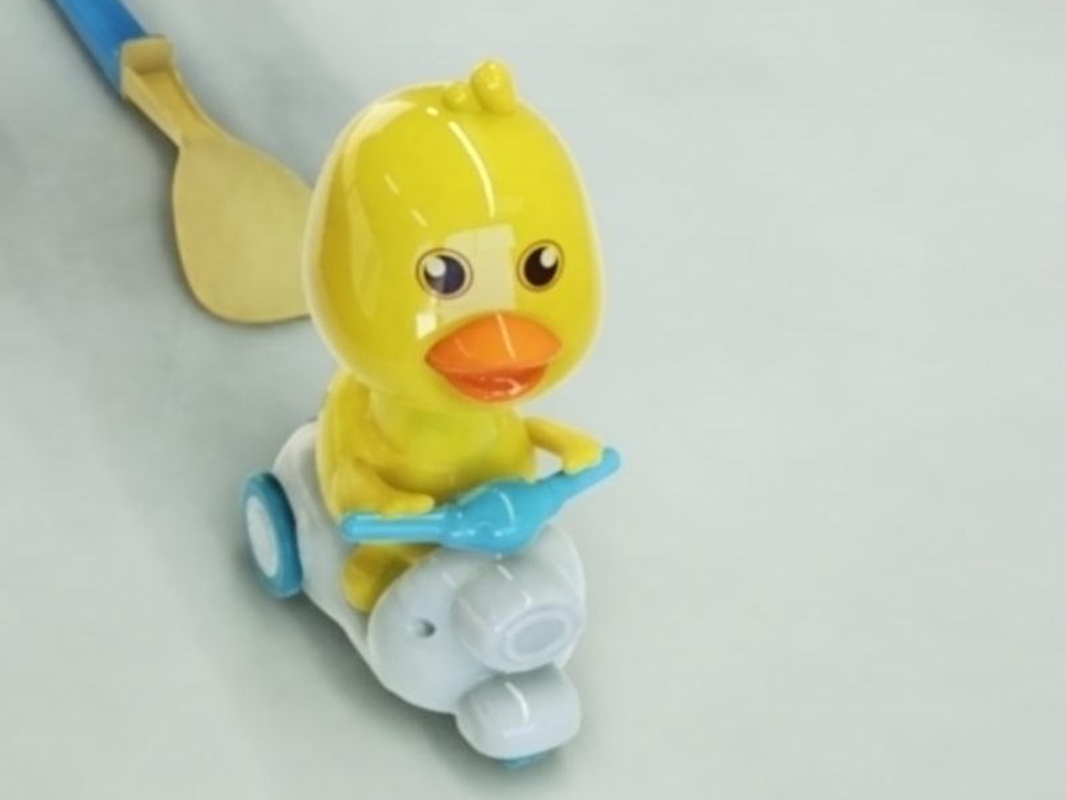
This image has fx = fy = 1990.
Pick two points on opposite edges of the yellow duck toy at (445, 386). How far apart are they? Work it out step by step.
Real size ≈ 11.8 cm
Endpoints: (396, 692), (499, 61)
Apparent size = sqrt((499 - 396)^2 + (692 - 61)^2) = 639 px
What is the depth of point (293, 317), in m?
0.470
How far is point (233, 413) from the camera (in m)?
0.444
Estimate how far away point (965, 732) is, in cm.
40.5
